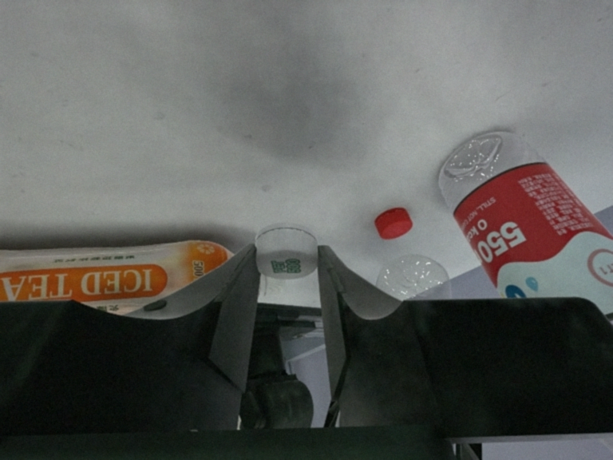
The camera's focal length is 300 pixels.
Operator: From this vantage point, how far off is the red bottle cap at (x=393, y=226) in cm? Return JSON.
Robot: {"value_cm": 26.1}
Operator: From this vantage point, how far off is pixel (x=81, y=272) in cm? Return JSON.
Robot: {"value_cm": 17.9}
Operator: From this vantage point, how far off is pixel (x=539, y=142) in cm? Return JSON.
Robot: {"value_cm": 23.1}
Operator: From this vantage point, how far off is pixel (x=197, y=327) in cm? Return JSON.
Robot: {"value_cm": 7.1}
Operator: From this vantage point, how far off is pixel (x=358, y=67) in cm? Return JSON.
Robot: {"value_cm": 14.6}
